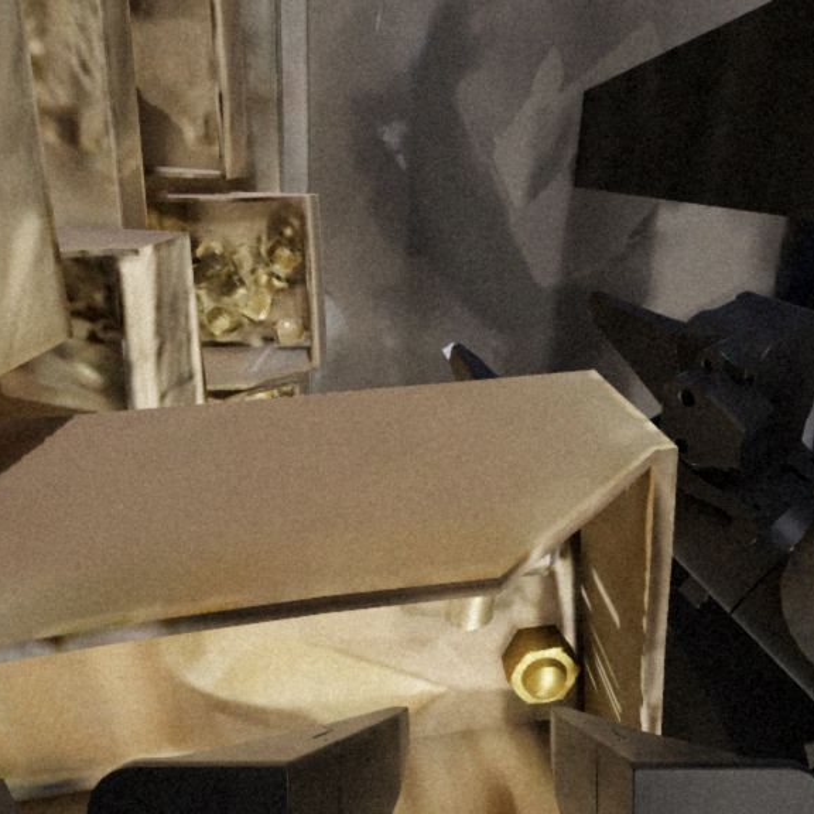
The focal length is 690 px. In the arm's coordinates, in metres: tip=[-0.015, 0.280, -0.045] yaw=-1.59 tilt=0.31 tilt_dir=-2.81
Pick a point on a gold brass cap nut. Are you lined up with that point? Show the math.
Gold brass cap nut: at (526, 657)
Where the gripper would land: (470, 625)
Error right in the image ≈ 0.017 m
Error up in the image ≈ -0.017 m
Image right, in the arm's axes = (cos(yaw), sin(yaw)) = (cos(-1.59), sin(-1.59)) = (-0.019, -1.000)
Image up, in the arm's axes = (-sin(yaw), cos(yaw)) = (1.000, -0.019)
Move = error right × image right + error up × image up = 0.017 × (-0.019, -1.000) + (-0.017) × (1.000, -0.019) = (-0.017, -0.017) m
New position = tip + move = (-0.015, 0.280) + (-0.017, -0.017) = (-0.032, 0.263) m
Distance to move = √((-0.017)² + (-0.017)²) = 0.024 m
Lined up (within 0.02 m)? 0.024 ≥ 0.02, so no
